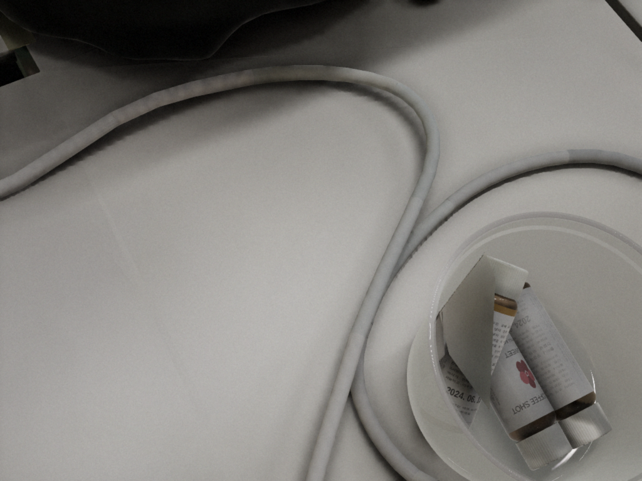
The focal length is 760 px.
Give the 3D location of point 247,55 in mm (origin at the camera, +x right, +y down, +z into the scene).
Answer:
(-41, -104, 427)

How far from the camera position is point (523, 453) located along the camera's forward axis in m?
0.341

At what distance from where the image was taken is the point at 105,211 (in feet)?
1.235

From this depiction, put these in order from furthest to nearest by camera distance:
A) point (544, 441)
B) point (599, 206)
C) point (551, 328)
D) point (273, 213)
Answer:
point (599, 206) → point (273, 213) → point (551, 328) → point (544, 441)

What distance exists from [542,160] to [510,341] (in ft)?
0.377

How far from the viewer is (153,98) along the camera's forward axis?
1.276ft

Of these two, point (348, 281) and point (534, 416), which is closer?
point (534, 416)

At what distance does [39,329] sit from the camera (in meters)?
0.348

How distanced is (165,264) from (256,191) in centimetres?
6.1

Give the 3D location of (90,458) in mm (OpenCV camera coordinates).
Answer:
(-99, 94, 328)

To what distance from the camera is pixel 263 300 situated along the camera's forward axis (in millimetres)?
369

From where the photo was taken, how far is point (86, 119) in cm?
39.6

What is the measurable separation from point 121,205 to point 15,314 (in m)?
0.072

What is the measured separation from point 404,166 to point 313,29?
0.330ft

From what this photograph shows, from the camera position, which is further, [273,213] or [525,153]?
[525,153]

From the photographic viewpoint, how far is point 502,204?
16.13 inches

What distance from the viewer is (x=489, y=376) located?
1.032 feet
